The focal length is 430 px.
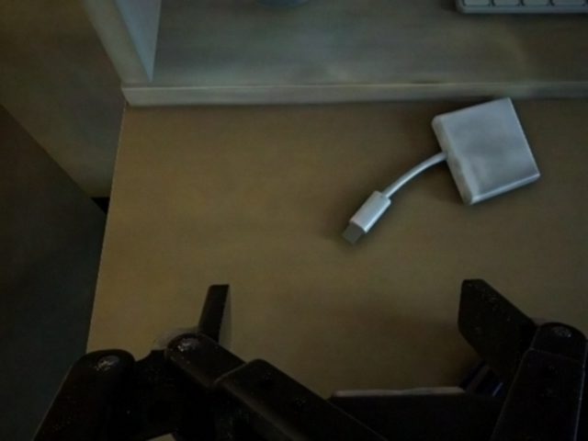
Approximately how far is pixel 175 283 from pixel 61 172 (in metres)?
0.52

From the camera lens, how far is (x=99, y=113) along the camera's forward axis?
70.9 centimetres

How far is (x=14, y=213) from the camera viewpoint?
0.53 m

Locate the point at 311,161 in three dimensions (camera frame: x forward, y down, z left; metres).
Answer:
(0.251, -0.035, -0.011)

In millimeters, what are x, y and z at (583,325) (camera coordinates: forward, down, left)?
(216, 53, -146)

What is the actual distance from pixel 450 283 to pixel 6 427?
54.1cm

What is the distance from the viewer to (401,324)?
0.705 ft

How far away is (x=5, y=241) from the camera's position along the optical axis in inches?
20.04

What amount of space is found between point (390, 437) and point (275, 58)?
22.8 cm

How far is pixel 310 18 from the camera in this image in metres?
0.27

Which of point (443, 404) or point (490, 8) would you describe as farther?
point (490, 8)

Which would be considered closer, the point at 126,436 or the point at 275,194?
the point at 126,436

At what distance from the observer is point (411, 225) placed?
0.775 feet

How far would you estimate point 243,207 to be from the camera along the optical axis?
23.9 cm

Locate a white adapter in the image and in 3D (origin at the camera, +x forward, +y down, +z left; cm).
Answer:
[495,130], at (25.0, -5.3, -11.8)

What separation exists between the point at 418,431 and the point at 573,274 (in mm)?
189

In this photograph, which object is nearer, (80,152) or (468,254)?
(468,254)

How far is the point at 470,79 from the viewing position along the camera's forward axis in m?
0.26
